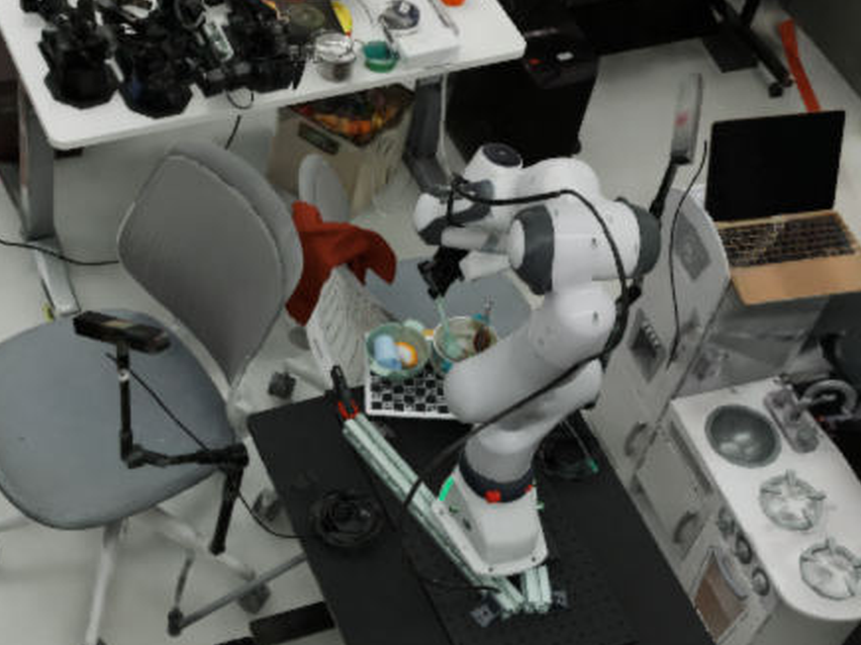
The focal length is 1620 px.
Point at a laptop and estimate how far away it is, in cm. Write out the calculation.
Pixel: (790, 206)
Edges: (780, 114), (802, 298)
Size in pixels = sqrt((802 - 780)**2 + (298 - 114)**2) = 185 px
Physical size ~ 37.0 cm
Distance from the camera = focal length * physical size / size in pixels = 1620 * 37.0 / 185 = 324.0 cm
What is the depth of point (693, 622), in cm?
279.5
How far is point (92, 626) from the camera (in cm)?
340.1
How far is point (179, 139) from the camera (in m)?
4.475
